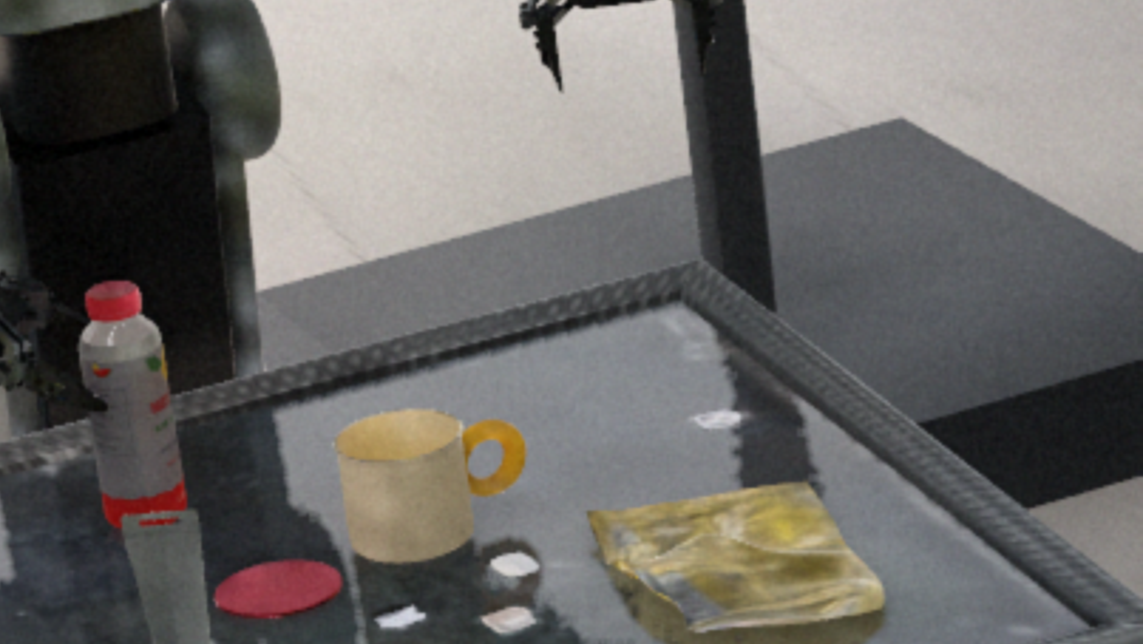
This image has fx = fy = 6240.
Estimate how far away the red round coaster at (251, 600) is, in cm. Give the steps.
Actual span ≈ 9.0 cm
Edges: (215, 597), (342, 581)
Span in the image = √((342 - 215)² + (597 - 581)²) = 128 px
Distance from the camera = focal length × actual span / span in the image = 6240 × 9.0 / 128 = 438.8 cm
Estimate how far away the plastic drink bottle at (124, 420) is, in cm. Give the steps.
Actual span ≈ 5.9 cm
Edges: (91, 426), (172, 413)
Span in the image = √((172 - 91)² + (426 - 413)²) = 82 px
Distance from the camera = focal length × actual span / span in the image = 6240 × 5.9 / 82 = 449.0 cm
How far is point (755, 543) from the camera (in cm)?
433.0
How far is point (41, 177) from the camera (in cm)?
466.6
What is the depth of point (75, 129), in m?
4.66
